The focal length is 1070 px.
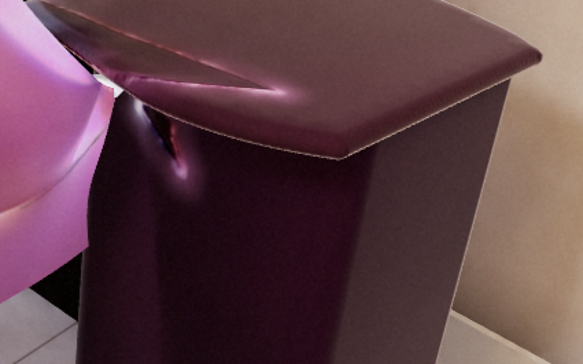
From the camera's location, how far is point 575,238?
43.87 inches

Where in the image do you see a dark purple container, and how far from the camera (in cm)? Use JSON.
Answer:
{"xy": [369, 43], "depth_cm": 78.6}

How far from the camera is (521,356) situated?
119.0cm

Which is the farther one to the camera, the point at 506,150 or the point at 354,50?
the point at 506,150

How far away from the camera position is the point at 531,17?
3.506ft

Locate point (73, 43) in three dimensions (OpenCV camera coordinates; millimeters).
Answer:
(-148, -94, 723)

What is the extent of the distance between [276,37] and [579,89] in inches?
16.38

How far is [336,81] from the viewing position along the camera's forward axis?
0.713 meters

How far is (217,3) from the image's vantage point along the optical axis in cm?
81.3

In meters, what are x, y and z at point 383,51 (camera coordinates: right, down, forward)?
(0.067, -0.095, 0.776)

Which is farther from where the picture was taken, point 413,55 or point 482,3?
point 482,3

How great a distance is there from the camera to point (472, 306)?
1.224 m

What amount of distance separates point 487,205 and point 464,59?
1.342 feet

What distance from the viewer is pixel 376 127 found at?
0.665m

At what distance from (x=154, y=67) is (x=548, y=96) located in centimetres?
52.2

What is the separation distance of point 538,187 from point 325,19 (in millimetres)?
406

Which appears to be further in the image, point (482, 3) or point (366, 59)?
point (482, 3)

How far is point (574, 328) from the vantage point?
1149 millimetres
